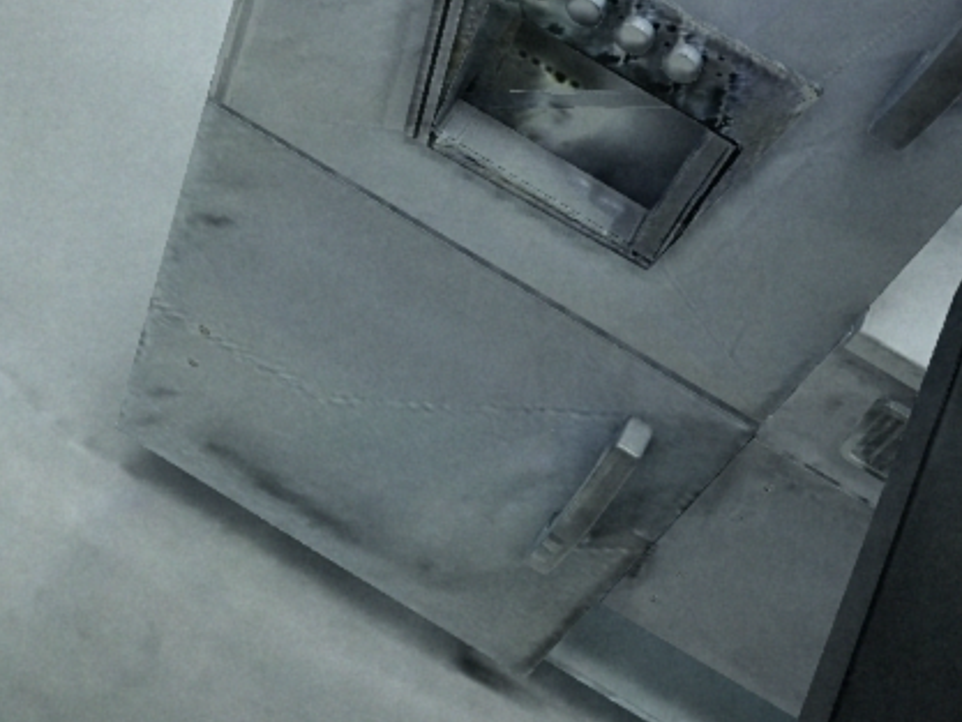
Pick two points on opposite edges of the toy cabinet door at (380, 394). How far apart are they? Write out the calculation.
Physical size ≈ 25.7 cm
Endpoints: (161, 264), (643, 551)
Size in pixels = √((643 - 161)² + (551 - 264)²) = 561 px
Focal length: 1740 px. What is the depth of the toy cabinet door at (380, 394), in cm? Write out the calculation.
Distance = focal length × physical size / size in pixels = 1740 × 25.7 / 561 = 79.7 cm
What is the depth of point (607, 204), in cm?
65.6
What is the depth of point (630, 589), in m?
0.820
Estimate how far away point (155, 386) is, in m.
0.885
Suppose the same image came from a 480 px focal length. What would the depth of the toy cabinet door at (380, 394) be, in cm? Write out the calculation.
Distance = focal length × physical size / size in pixels = 480 × 25.7 / 561 = 22.0 cm
